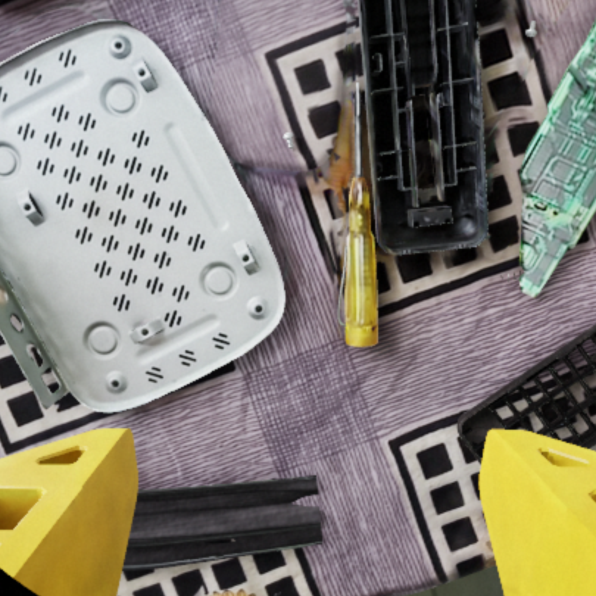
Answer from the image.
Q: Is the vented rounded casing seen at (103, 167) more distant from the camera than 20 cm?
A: Yes.
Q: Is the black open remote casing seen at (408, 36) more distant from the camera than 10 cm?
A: Yes.
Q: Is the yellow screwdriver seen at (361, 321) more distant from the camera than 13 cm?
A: Yes.
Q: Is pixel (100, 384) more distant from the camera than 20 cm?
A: Yes.
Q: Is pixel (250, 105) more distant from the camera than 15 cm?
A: Yes.
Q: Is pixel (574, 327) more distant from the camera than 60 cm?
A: No.
